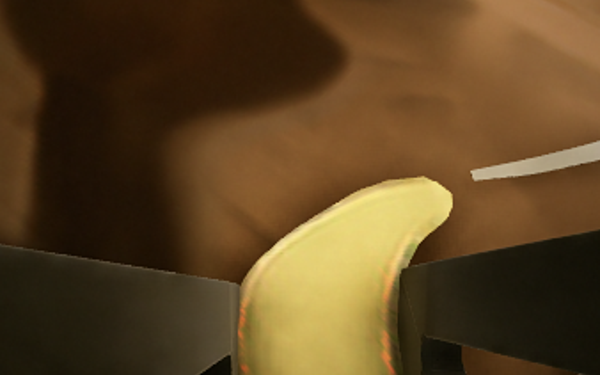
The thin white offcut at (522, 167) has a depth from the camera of 11 centimetres.
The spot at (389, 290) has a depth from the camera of 9 centimetres.
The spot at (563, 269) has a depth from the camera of 4 centimetres.
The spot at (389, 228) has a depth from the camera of 9 centimetres.
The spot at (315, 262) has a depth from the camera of 9 centimetres.
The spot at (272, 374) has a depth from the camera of 8 centimetres.
